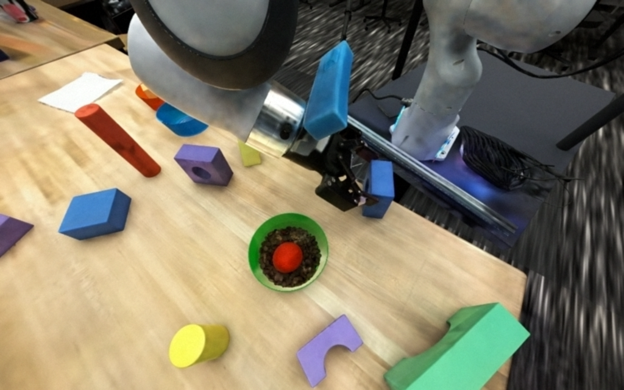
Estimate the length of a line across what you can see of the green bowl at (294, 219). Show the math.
True size ≈ 12.1 cm
Edges: (248, 252), (328, 252)
Size in pixels = 328 - 248 = 80 px
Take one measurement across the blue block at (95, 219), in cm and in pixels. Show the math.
True size ≈ 8.3 cm
Edges: (90, 193), (99, 236)
Size in pixels = sqrt((99 - 90)^2 + (236 - 193)^2) = 44 px
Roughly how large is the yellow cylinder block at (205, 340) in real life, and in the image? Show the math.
True size ≈ 7.8 cm
Edges: (168, 351), (229, 333)
Size in pixels = sqrt((229 - 168)^2 + (351 - 333)^2) = 64 px
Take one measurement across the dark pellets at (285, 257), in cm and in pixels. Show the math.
True size ≈ 9.7 cm
Edges: (259, 263), (319, 250)
Size in pixels = sqrt((319 - 259)^2 + (263 - 250)^2) = 61 px
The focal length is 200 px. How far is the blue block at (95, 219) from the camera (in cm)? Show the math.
Depth = focal length * true size / size in pixels = 200 * 8.3 / 44 = 37.7 cm
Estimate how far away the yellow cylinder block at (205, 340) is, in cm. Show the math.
Depth = focal length * true size / size in pixels = 200 * 7.8 / 64 = 24.4 cm
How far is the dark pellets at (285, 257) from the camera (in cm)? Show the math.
Depth = focal length * true size / size in pixels = 200 * 9.7 / 61 = 31.8 cm
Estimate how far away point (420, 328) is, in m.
0.29
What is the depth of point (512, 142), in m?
0.63
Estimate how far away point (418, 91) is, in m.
0.49
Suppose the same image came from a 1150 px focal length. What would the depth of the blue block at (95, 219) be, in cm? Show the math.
Depth = focal length * true size / size in pixels = 1150 * 8.3 / 44 = 216.9 cm
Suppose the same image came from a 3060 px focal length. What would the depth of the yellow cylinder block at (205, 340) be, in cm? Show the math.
Depth = focal length * true size / size in pixels = 3060 * 7.8 / 64 = 372.9 cm
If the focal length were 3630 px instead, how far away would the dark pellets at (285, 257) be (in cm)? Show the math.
Depth = focal length * true size / size in pixels = 3630 * 9.7 / 61 = 577.2 cm
